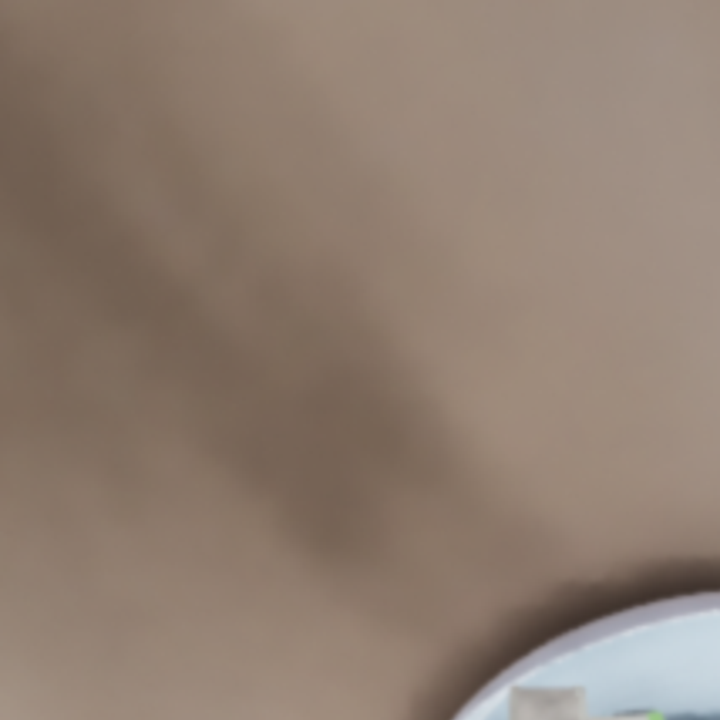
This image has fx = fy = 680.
relative depth point [109, 681] wrt point [280, 82] (mm): 77
larger camera distance point [193, 587] or point [412, 334]: point [193, 587]
point [556, 233] vs point [496, 580] farther: point [496, 580]
point [529, 577] range from camera (mm): 182
